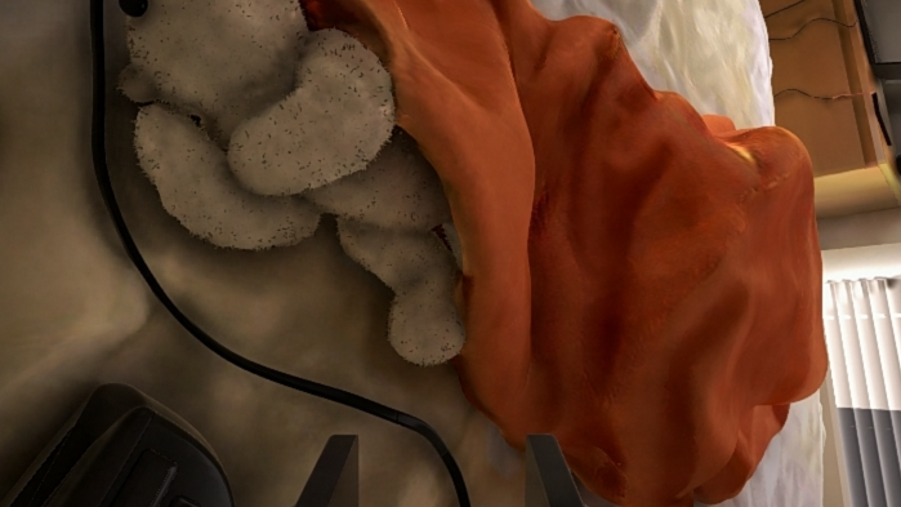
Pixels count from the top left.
The arm's lateral step to align the jaws with the orange blanket at <623, 228> is 98mm right.
In the pointing direction, the distance still to close between the jaws and the orange blanket at <623, 228> is 178mm.
Measured at the fingertips, my distance to the white plush toy at <228, 61> is 139mm.
